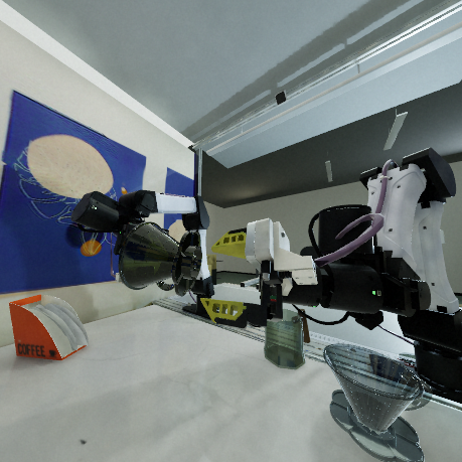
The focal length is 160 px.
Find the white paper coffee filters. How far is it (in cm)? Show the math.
Position in the image: (81, 334)
Endpoints: (55, 304), (88, 344)
Size in pixels = √((88 − 55)² + (344 − 304)²) = 52 px
Actual size ≈ 13.5 cm
Distance from the camera = focal length × actual size ÷ size in pixels = 160 × 13.5 ÷ 52 = 41.5 cm
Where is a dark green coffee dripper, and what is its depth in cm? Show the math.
Position in the image: (143, 258)
Endpoints: (119, 252), (201, 264)
Size in pixels = √((201 − 119)² + (264 − 252)²) = 83 px
Actual size ≈ 11.4 cm
Distance from the camera = focal length × actual size ÷ size in pixels = 160 × 11.4 ÷ 83 = 22.0 cm
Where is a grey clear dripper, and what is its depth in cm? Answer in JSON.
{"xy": [364, 376], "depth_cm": 25.5}
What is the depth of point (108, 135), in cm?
68.6
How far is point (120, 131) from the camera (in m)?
0.726
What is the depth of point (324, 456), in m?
0.195
